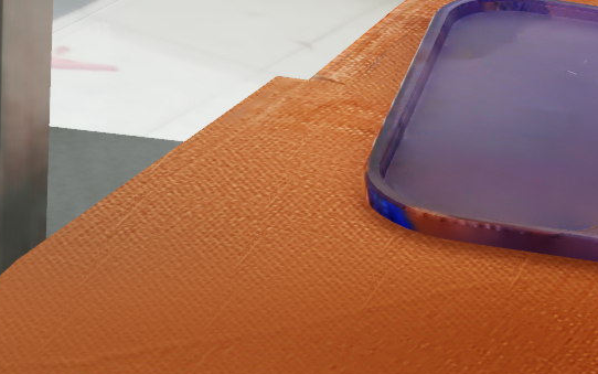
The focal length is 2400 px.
In camera coordinates, the spot at pixel 577,138 has a depth of 795 mm.
The difference in camera distance, the spot at pixel 38,174 minus the spot at pixel 567,159, is 400 mm.
In the real scene, the spot at pixel 577,138 and the spot at pixel 567,159 are separated by 18 mm, point to point.
The image puts the purple tray at pixel 548,146 at a depth of 788 mm.
